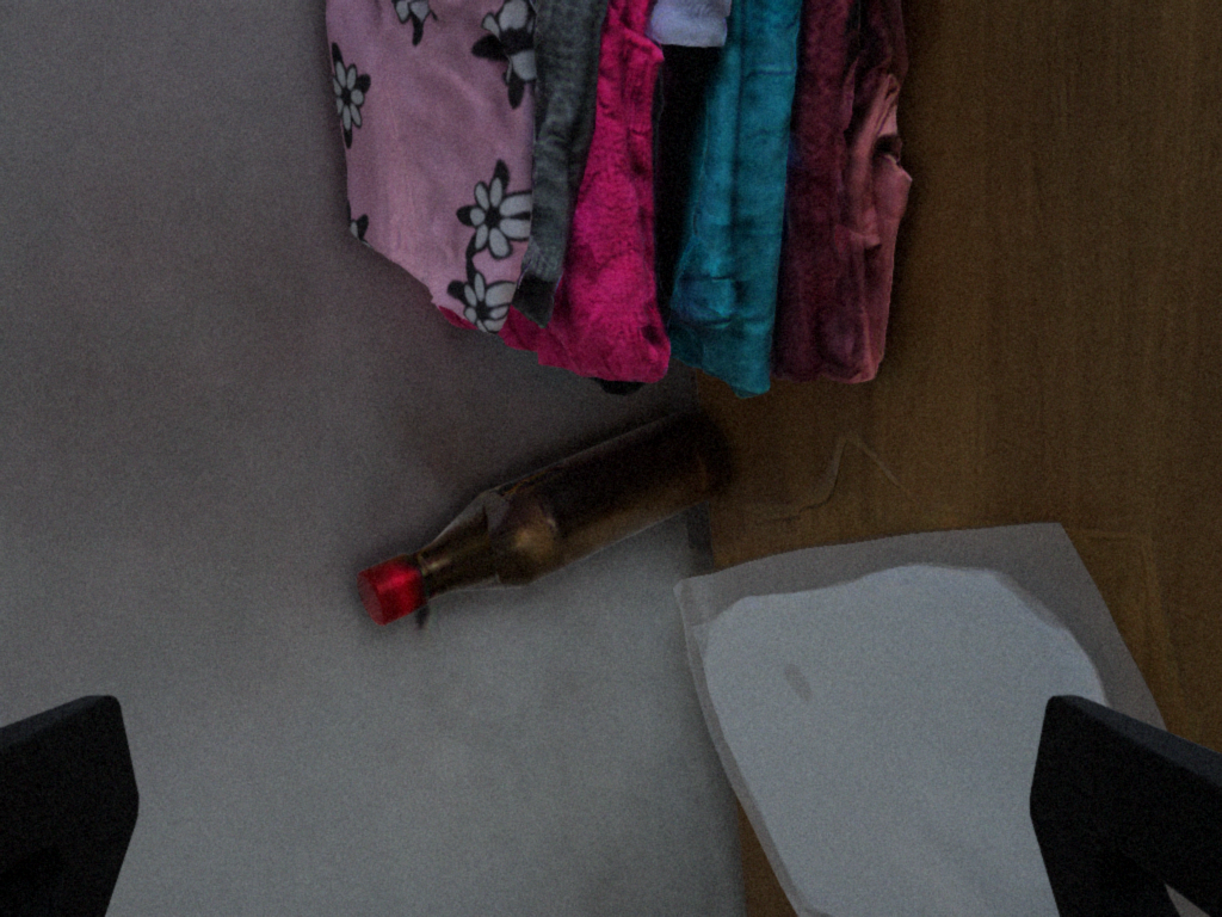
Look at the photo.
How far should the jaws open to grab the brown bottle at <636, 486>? 6 centimeters
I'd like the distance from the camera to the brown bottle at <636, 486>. 63 centimeters
